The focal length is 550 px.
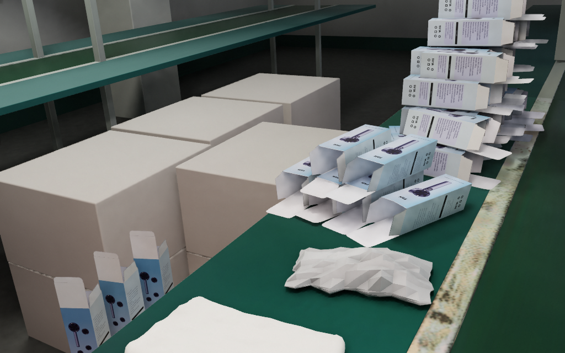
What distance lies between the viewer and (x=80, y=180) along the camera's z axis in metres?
1.609

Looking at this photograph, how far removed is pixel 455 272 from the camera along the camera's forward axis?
79.8 cm

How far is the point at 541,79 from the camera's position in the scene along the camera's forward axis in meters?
1.888

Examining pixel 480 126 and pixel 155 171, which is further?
pixel 155 171

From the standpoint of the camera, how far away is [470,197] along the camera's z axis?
1032mm

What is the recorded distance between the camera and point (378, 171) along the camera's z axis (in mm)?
906

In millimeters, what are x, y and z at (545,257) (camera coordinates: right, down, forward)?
(398, 122, 830)

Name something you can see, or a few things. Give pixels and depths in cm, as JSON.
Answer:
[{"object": "carton", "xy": [384, 161], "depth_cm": 91.7}]

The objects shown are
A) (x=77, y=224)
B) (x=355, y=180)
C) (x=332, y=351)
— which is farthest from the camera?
(x=77, y=224)

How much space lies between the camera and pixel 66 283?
40.40 inches

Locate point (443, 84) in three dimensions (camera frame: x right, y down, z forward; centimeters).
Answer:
(34.4, -19.7, 117.3)

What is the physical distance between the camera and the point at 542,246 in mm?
859

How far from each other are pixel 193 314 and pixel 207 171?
955 millimetres

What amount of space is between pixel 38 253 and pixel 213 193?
0.568 m

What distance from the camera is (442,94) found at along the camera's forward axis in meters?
1.177

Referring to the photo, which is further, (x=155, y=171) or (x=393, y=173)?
(x=155, y=171)

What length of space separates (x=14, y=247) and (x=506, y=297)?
4.982ft

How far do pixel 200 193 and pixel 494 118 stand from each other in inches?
34.49
